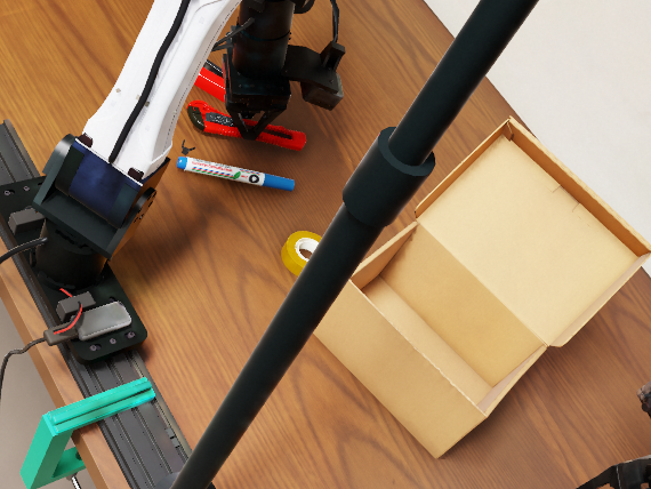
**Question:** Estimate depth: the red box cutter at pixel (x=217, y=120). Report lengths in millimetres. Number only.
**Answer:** 1083

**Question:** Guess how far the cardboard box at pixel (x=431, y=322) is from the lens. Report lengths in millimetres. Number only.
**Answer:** 1055

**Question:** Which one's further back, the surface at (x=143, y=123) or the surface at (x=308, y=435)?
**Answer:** surface at (x=308, y=435)

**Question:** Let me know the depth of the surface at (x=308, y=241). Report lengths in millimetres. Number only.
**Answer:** 1043

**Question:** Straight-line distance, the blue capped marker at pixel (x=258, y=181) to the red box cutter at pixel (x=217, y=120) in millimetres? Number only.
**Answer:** 88

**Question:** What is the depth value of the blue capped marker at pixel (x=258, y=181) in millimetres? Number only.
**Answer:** 1070

